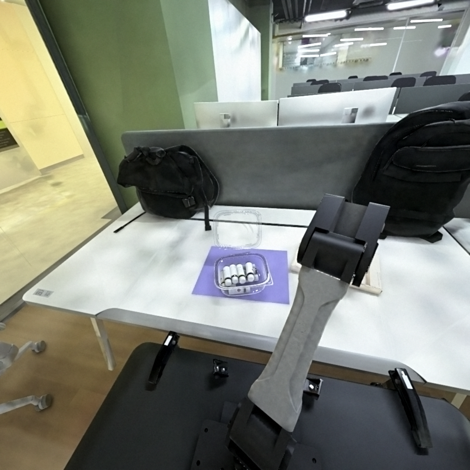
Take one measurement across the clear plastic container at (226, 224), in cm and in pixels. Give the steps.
True size ≈ 18.0 cm
Edges: (213, 229), (261, 229)
Size in pixels = 261 − 213 = 48 px
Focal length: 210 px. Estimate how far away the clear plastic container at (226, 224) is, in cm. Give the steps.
Distance from the camera = focal length × true size ÷ size in pixels = 210 × 18.0 ÷ 48 = 78.8 cm
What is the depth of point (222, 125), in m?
1.33
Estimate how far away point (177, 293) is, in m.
0.73
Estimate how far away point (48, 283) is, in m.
0.81
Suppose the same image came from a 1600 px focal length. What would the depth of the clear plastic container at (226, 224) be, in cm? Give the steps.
Distance from the camera = focal length × true size ÷ size in pixels = 1600 × 18.0 ÷ 48 = 600.0 cm
